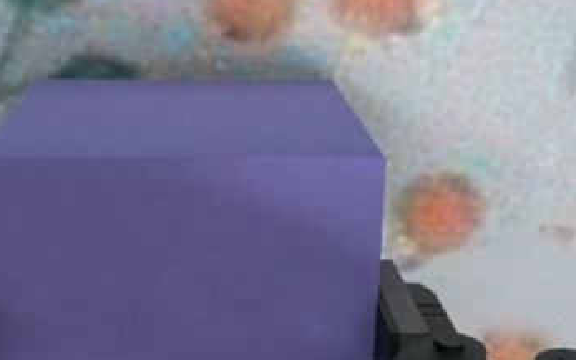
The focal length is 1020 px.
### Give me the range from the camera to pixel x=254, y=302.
around 18.4 centimeters

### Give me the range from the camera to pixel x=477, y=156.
around 25.4 centimeters

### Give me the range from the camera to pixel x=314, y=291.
around 18.5 centimeters

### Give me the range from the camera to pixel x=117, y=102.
around 21.5 centimeters

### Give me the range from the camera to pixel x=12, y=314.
around 18.1 centimeters

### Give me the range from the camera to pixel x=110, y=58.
around 23.8 centimeters

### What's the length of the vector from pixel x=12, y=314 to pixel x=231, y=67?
around 8.7 centimeters

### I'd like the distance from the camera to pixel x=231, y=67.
around 24.2 centimeters

